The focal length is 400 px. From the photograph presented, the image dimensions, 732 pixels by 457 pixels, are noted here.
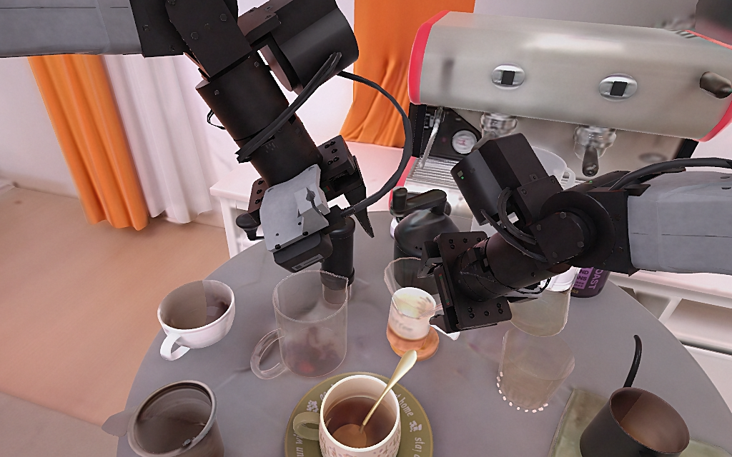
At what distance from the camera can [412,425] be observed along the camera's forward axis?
47.8cm

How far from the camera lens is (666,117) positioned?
764mm

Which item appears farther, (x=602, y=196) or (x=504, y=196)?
(x=504, y=196)

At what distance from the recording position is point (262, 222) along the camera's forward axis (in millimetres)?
319

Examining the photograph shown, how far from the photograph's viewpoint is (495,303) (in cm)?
42.6

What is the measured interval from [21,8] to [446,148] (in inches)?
35.60

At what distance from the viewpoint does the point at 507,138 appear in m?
0.344

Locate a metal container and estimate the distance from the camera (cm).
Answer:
[187,420], 46.8 cm

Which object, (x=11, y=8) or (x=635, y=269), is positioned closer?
(x=11, y=8)

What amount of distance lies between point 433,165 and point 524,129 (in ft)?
0.746

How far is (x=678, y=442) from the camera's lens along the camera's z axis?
412 mm

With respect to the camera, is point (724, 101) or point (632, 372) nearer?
point (632, 372)

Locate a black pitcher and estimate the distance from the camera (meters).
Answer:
[625,432], 0.399 meters

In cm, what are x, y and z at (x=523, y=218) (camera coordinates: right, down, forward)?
(13.2, -0.8, 33.7)

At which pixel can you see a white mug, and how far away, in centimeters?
(190, 303), 61.5 centimeters

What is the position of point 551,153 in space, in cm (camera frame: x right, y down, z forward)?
(32.1, -12.9, 69.5)

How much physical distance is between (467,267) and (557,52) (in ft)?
1.979

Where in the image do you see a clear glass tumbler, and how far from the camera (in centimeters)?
[528,364], 56.0 centimeters

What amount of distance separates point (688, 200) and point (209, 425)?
0.433 m

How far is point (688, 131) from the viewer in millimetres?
780

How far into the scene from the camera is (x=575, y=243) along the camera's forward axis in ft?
0.883
